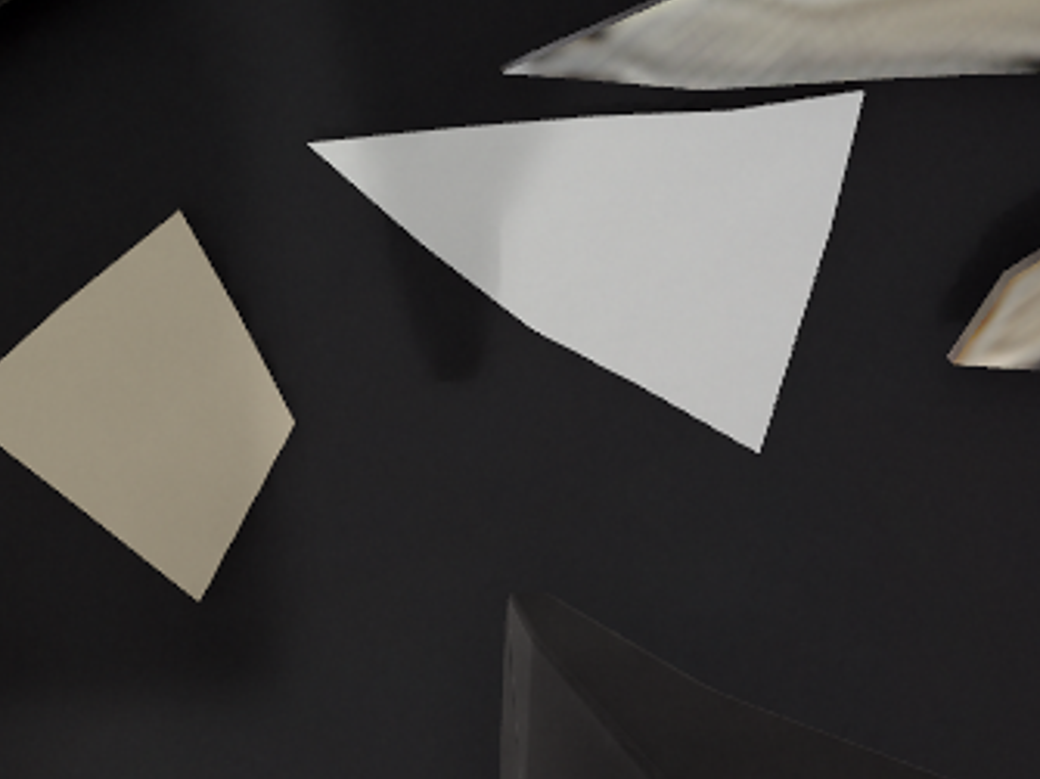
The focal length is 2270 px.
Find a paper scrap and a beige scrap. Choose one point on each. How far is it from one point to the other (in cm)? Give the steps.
Paper scrap: pixel (606, 259), depth ≈ 16.0 cm
Beige scrap: pixel (150, 336), depth ≈ 16.2 cm
Offset across the image ≈ 3.3 cm
Depth offset = 16.2 - 16.0 = 0.2 cm
Distance = √(offset across the image² + depth offset²) = √(3.3² + 0.2²) = 3.3 cm
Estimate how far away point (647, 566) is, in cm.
17.2
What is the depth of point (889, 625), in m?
0.175
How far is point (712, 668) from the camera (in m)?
0.176
